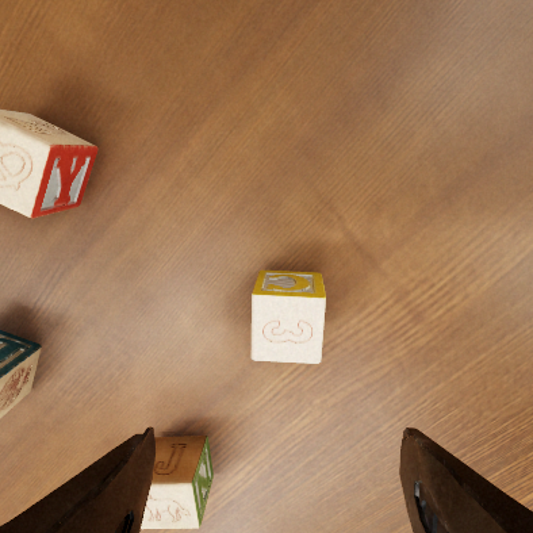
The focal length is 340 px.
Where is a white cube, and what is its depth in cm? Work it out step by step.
Location: (291, 317)
Opposite edges: (285, 362), (290, 271)
Apparent span = √((290 − 285)² + (362 − 271)²) = 91 px
Real span ≈ 4.0 cm
Depth = focal length × real span / apparent span = 340 × 4.0 / 91 = 14.9 cm
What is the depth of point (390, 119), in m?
0.144
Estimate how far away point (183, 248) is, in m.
0.162
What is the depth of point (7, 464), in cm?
20.1
